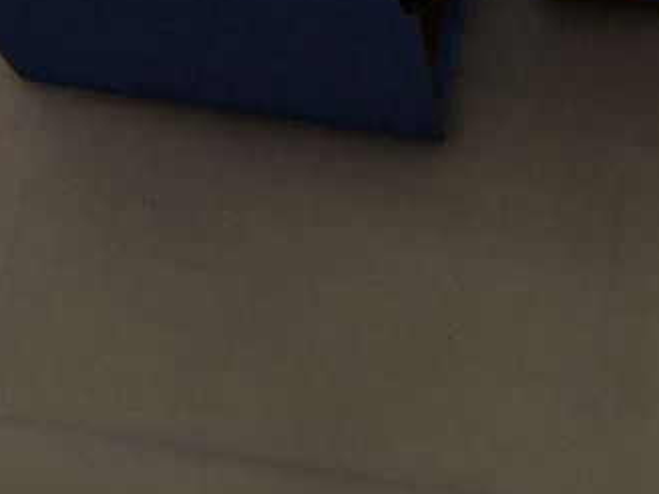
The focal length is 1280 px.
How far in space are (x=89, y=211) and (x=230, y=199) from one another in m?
0.10

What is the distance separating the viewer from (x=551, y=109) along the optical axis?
87.0cm

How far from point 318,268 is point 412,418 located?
117mm

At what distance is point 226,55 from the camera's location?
764mm

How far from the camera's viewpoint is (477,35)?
2.913 feet

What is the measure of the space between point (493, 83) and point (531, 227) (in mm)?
105

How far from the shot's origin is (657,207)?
2.778ft

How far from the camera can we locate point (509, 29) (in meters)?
0.89

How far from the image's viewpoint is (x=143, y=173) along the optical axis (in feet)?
2.91

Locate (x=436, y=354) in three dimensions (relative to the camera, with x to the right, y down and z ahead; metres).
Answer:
(0.069, 0.069, 0.837)

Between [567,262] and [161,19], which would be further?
[567,262]

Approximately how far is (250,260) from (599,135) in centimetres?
24.8

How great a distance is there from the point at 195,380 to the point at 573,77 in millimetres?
326

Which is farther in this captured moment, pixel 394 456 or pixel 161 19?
pixel 394 456

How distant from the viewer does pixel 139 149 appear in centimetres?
89.1

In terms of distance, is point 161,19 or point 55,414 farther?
point 55,414

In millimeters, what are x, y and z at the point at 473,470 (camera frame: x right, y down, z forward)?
(90, 141, 817)

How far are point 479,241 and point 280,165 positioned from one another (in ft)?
0.47

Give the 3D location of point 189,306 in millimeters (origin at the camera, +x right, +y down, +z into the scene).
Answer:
(-94, 40, 860)

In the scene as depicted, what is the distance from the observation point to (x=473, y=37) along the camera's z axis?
0.89m

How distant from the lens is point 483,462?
32.19 inches
